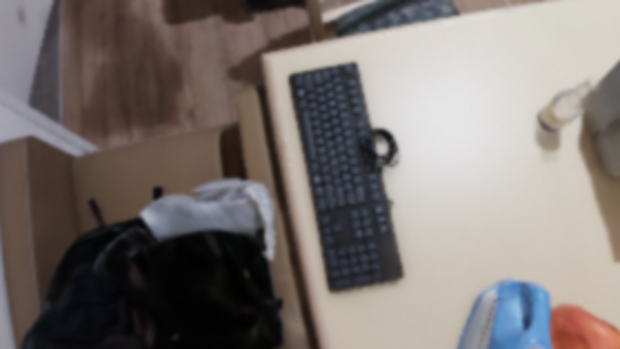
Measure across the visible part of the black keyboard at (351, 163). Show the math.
Physical span ~ 44.2 cm
Endpoints: (333, 66), (375, 284)
Apparent span = sqrt((375 - 333)**2 + (284 - 66)**2) = 222 px
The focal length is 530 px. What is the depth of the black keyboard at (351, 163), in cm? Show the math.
Depth = focal length * physical span / apparent span = 530 * 44.2 / 222 = 105.5 cm
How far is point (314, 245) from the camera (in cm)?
100.5
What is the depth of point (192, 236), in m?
0.907
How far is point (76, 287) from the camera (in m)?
0.997
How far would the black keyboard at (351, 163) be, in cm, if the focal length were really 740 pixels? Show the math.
Depth = focal length * physical span / apparent span = 740 * 44.2 / 222 = 147.3 cm
